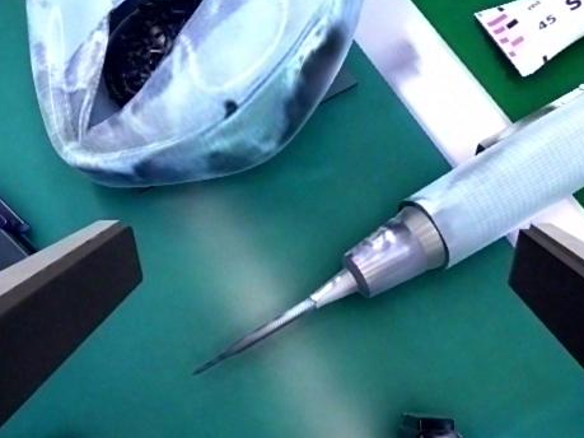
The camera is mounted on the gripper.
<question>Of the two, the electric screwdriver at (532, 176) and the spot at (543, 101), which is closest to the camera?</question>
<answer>the electric screwdriver at (532, 176)</answer>
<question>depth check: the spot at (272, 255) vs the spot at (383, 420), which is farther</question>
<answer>the spot at (272, 255)</answer>
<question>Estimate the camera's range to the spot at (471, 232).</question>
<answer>154 millimetres</answer>
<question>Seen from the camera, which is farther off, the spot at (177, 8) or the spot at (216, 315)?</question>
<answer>the spot at (177, 8)</answer>
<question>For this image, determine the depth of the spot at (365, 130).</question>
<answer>211 millimetres</answer>
